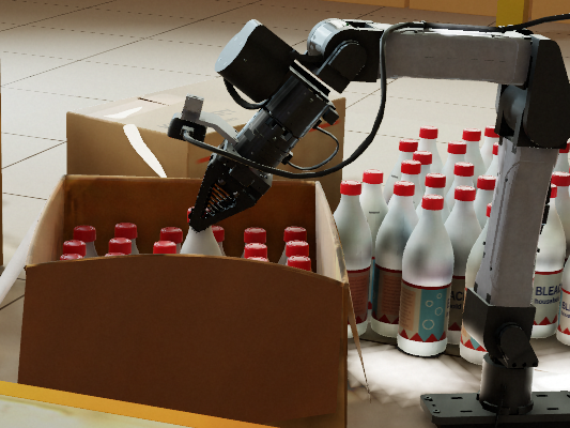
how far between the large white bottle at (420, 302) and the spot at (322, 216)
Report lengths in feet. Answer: 0.8
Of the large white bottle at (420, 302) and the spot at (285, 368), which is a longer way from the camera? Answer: large white bottle at (420, 302)
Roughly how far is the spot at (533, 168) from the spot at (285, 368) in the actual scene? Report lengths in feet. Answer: 1.3
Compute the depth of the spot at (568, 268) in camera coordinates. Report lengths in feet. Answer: 6.9
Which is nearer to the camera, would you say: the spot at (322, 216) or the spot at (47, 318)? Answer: spot at (47, 318)
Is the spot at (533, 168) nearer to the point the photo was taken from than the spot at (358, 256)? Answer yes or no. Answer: Yes
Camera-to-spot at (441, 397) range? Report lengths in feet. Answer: 6.1
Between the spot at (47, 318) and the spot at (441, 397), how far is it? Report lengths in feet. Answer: 1.8
